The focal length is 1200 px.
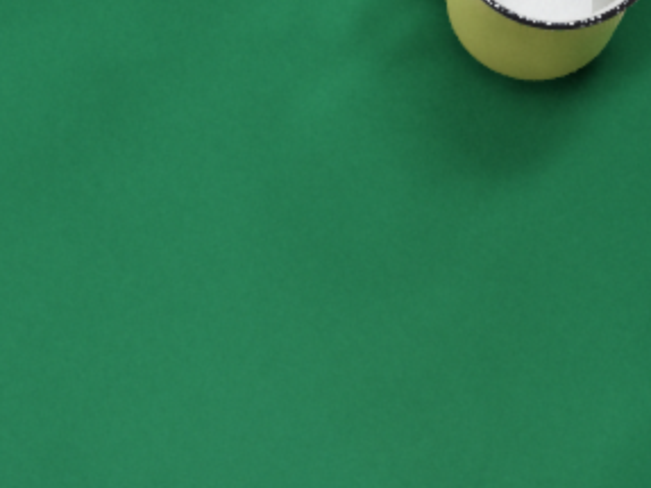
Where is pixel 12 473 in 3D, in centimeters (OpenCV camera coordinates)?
(-14.9, 10.9, 57.2)

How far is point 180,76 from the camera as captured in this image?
2.011ft

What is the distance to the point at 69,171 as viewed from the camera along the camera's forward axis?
0.603 meters

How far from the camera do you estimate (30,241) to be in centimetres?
59.6

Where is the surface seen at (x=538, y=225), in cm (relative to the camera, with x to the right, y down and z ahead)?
(10.5, -0.9, 59.1)

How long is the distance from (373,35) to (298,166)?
0.259 feet

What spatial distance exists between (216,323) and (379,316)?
80mm

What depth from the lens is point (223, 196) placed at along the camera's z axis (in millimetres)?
599

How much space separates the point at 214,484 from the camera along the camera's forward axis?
56.9cm

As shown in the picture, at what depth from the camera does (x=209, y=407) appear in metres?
0.577

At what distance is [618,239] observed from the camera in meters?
0.588

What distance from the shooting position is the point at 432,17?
61.5cm

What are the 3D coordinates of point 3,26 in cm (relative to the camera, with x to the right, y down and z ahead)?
(-16.6, -11.2, 62.1)

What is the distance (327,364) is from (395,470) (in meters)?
0.060

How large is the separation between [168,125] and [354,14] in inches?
4.36

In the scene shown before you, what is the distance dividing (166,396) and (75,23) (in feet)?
0.650

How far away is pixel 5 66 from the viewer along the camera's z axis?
2.021ft

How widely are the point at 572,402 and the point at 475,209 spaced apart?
10.5 cm
